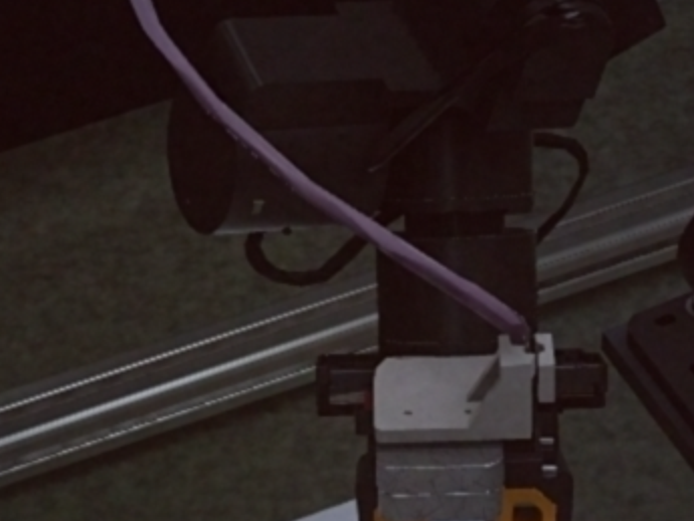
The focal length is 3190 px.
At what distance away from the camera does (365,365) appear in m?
1.138

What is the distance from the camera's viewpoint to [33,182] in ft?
7.793

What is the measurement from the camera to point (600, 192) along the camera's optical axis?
2.351m

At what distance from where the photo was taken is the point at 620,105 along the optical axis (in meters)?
2.417

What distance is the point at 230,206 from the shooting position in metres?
1.069

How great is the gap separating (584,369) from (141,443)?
110.6 cm

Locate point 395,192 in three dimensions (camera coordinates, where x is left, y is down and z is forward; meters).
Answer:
(-0.017, -0.024, 1.115)

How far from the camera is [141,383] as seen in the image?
214.4 cm

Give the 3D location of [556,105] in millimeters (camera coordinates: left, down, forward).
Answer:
(-71, -52, 1081)

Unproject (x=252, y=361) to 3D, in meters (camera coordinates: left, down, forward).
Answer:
(0.064, 0.068, 2.159)

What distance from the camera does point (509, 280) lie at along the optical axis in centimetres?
111.5

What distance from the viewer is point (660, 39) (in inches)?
97.24

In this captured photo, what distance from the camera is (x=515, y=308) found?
3.664 feet

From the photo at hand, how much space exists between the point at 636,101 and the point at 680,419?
42.22 inches

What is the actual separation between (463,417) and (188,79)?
0.145 meters

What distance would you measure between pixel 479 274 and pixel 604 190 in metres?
1.252
